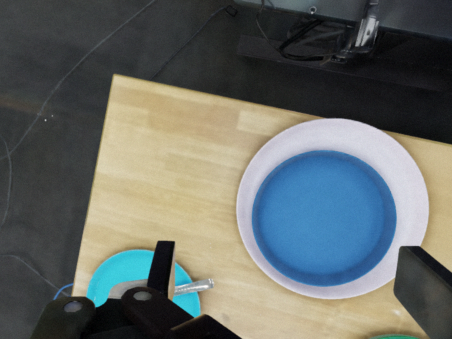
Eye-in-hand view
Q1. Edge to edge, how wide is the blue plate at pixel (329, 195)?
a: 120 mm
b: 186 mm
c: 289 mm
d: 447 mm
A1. b

